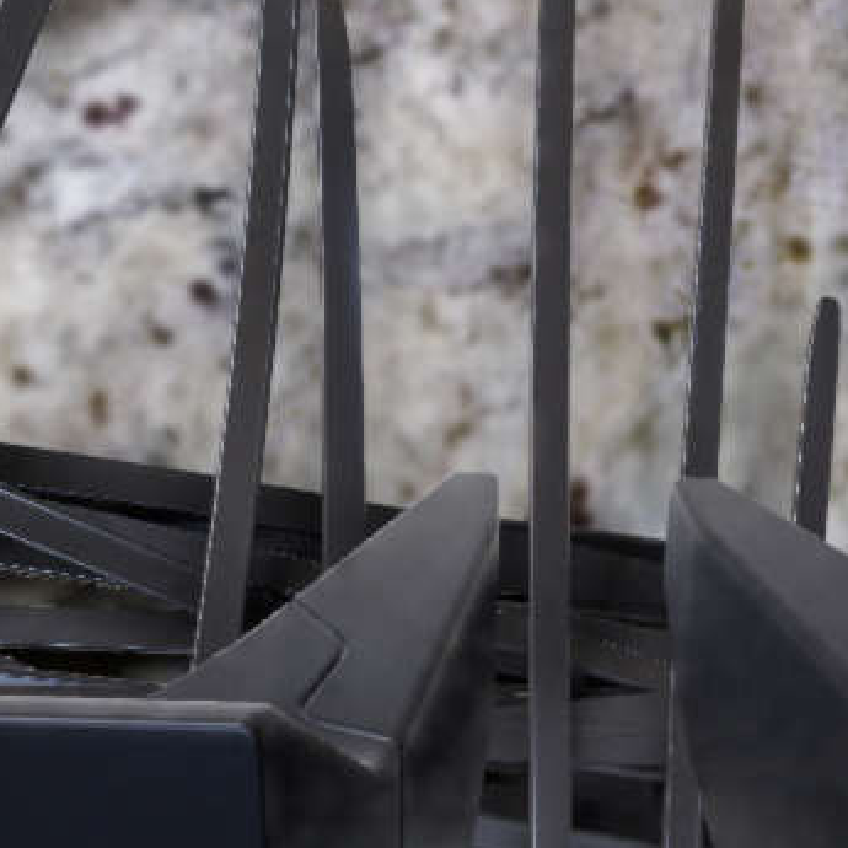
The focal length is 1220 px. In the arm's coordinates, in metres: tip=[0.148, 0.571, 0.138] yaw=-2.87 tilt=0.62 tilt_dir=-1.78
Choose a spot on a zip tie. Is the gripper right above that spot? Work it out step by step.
Zip tie: at (544, 446)
Going straight down, the gripper lands at: (452, 542)
Offset right in the image ≈ 0.007 m
Offset up in the image ≈ 0.011 m
Image right, in the arm's axes = (cos(yaw), sin(yaw)) = (cos(-2.87), sin(-2.87)) = (-0.963, -0.268)
Image up, in the arm's axes = (-sin(yaw), cos(yaw)) = (0.268, -0.963)
Move = offset right × image right + offset up × image up = 0.007 × (-0.963, -0.268) + 0.011 × (0.268, -0.963) = (-0.004, -0.012) m
Goal = tip + move = (0.148, 0.571) + (-0.004, -0.012) = (0.144, 0.559) m
Length of the move = √((-0.004)² + (-0.012)²) = 0.013 m
Lined up (within 0.02 m)? 0.013 < 0.02, so yes
